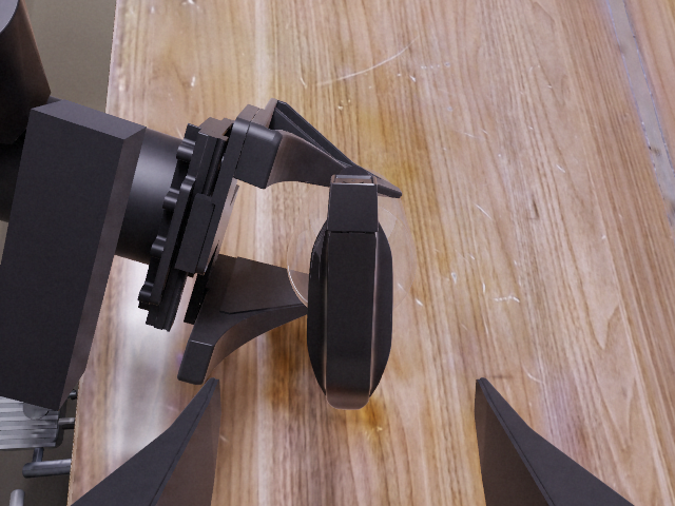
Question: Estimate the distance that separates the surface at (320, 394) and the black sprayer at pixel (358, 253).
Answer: About 234 mm, straight-line.

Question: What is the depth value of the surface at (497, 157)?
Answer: 513 mm, roughly.

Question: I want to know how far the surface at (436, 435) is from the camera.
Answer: That's 415 mm.

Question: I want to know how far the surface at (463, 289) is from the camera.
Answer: It's 461 mm away.

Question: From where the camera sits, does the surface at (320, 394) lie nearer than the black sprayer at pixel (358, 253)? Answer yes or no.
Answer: no

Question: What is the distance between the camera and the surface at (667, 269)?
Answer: Around 511 mm.

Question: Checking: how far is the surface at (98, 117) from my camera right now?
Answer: Roughly 183 mm from the viewpoint.

